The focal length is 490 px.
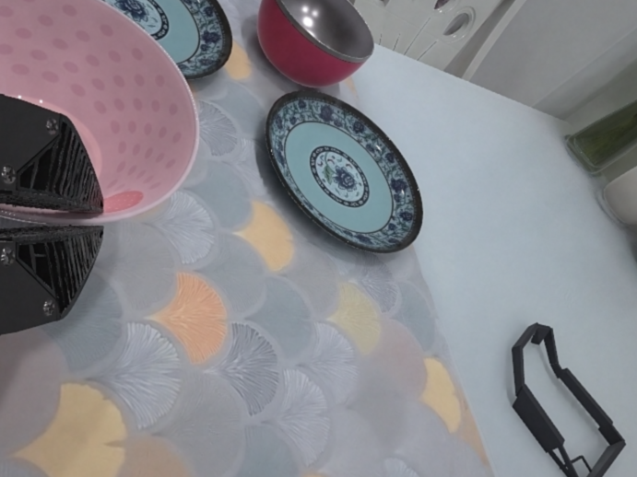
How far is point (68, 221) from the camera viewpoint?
0.168 meters

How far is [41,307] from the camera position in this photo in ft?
0.444

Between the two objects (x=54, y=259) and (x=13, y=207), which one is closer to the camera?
(x=54, y=259)

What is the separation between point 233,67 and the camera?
45.9cm

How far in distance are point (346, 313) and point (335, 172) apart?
14.3cm

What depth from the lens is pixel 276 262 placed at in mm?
370

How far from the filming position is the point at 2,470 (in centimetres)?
21.3

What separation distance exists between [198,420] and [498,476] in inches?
10.06

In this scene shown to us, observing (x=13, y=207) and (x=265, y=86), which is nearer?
(x=13, y=207)

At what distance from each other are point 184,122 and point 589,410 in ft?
1.585

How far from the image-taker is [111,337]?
0.270m

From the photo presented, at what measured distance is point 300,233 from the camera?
1.316 ft

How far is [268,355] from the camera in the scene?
1.068ft

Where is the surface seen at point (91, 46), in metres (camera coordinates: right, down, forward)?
(-0.121, -0.103, 0.254)

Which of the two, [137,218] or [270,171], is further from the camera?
[270,171]

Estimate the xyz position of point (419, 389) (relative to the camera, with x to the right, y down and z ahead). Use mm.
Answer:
(79, 119, 394)

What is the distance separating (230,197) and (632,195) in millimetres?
775
